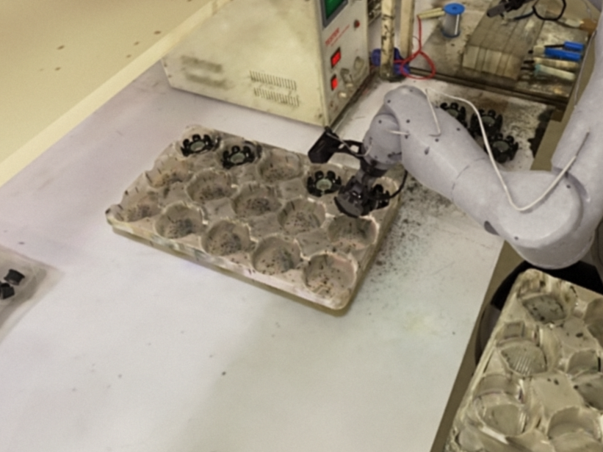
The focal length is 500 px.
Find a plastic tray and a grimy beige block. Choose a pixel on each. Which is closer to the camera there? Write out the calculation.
Plastic tray: at (280, 246), depth: about 106.8 cm
Grimy beige block: at (511, 42), depth: about 142.9 cm
Comparison: 106.8 < 142.9
Answer: plastic tray
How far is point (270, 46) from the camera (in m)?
1.223
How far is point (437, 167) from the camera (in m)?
0.708
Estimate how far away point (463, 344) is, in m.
0.945
